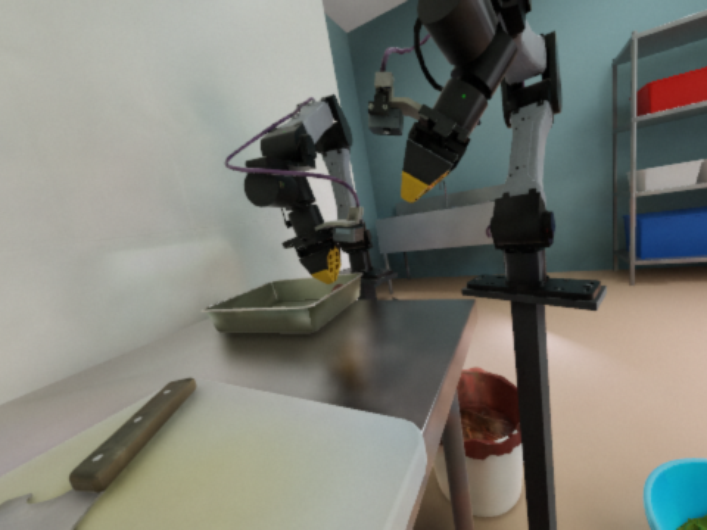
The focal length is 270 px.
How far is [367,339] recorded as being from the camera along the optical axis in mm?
402

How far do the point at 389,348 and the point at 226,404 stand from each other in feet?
0.62

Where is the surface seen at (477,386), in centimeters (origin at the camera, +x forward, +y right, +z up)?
(87.4, 43.0, -41.4)

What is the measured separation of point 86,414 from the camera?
370 mm

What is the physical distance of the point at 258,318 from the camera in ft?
1.64

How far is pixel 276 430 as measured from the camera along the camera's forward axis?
0.23 m

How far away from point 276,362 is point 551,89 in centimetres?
62.9

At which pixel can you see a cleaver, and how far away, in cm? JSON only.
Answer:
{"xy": [148, 423], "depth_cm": 25.3}

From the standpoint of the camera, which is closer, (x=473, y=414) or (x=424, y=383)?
(x=424, y=383)

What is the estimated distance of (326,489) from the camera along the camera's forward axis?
0.17 m

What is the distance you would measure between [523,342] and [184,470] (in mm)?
485

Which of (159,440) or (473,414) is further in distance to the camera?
(473,414)

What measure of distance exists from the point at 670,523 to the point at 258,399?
94.3 cm

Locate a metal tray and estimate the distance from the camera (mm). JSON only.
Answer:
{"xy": [304, 312], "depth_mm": 449}

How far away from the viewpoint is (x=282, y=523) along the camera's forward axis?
15.4 centimetres

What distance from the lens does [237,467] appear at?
20.0 centimetres

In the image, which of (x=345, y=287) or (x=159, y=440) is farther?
(x=345, y=287)

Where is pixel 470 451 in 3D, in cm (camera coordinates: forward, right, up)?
(62.4, 28.8, -45.0)

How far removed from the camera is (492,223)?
414 mm
